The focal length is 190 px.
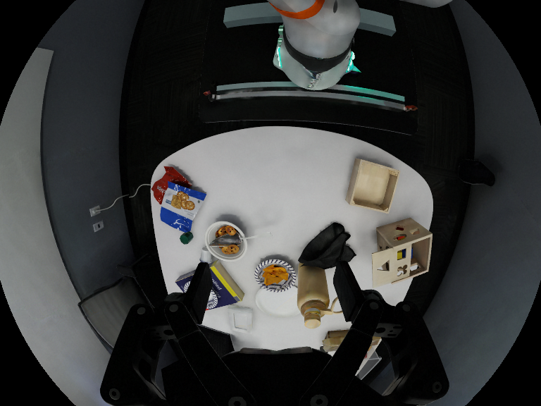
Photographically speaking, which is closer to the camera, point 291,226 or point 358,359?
point 358,359

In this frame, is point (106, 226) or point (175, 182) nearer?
point (175, 182)

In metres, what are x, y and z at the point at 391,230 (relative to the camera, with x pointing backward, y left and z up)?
(-0.524, -0.380, -0.085)

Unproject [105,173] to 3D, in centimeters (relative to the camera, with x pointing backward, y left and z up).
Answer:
(-126.3, 146.1, 25.9)

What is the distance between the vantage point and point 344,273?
108mm

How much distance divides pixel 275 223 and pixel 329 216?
0.173 metres

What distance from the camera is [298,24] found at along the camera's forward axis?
0.162 m

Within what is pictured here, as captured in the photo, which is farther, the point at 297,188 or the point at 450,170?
the point at 450,170

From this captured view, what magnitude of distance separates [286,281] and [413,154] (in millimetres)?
1317

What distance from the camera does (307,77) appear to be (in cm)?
32.9

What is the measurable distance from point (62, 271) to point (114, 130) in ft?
4.240

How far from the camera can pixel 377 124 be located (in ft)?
1.361

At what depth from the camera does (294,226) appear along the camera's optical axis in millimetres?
615

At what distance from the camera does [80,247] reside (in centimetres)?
100.6

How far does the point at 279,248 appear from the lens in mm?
644

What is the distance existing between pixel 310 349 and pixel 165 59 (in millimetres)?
1987

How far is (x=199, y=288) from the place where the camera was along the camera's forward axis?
0.099 m

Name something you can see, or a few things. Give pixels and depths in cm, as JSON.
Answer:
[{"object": "black cloth", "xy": [332, 248], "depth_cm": 56.3}, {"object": "cake server", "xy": [234, 238], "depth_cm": 60.8}, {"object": "tan water bottle", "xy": [319, 289], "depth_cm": 46.5}, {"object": "blue snack bag", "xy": [174, 200], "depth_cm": 59.5}, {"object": "open wooden box", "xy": [368, 189], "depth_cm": 54.4}, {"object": "wooden shape sorter cube", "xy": [389, 271], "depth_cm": 46.6}]
